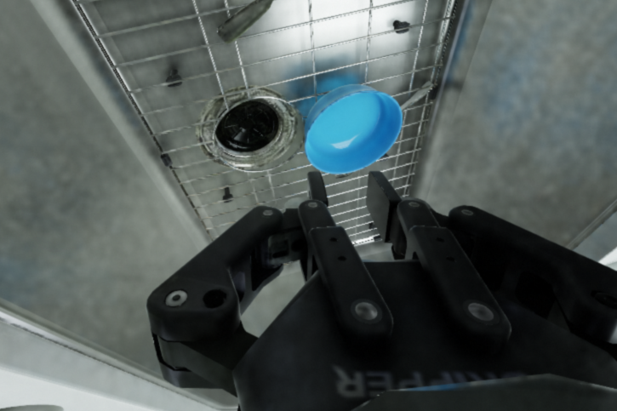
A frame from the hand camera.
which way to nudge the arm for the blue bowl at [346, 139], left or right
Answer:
right
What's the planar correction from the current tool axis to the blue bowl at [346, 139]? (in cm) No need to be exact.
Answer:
right 5, then down 4
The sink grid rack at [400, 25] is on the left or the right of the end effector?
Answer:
right
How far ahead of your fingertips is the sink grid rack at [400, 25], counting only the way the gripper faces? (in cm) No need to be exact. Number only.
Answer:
19
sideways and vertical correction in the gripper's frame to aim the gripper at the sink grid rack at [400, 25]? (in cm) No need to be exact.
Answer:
right 8, then up 9
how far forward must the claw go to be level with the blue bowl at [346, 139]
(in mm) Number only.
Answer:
230
